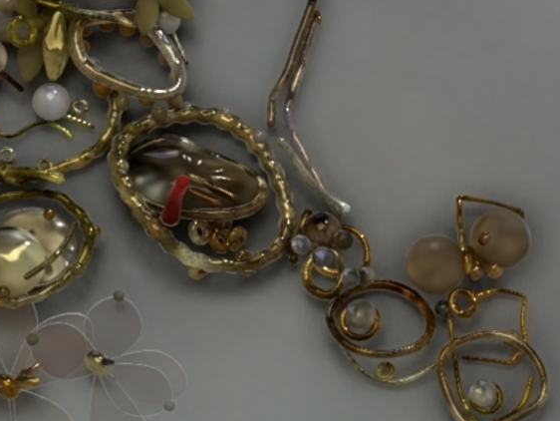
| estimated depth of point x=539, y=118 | 57.0 centimeters |
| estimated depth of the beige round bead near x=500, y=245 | 55.1 centimeters |
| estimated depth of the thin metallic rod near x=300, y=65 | 56.9 centimeters |
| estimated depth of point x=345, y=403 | 54.9 centimeters |
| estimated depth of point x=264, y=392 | 54.9 centimeters |
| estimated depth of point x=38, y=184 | 56.1 centimeters |
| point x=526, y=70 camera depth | 57.3 centimeters |
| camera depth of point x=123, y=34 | 57.0 centimeters |
